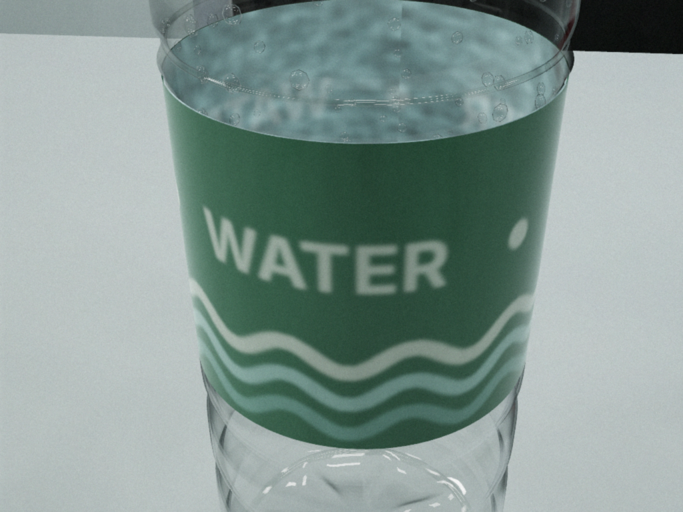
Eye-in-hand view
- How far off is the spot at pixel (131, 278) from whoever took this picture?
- Roughly 28.6 centimetres.
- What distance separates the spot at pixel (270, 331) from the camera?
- Around 12.2 centimetres.
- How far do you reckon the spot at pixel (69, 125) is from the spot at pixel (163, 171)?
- I get 7.3 centimetres.
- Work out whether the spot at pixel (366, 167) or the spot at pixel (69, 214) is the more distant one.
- That's the spot at pixel (69, 214).
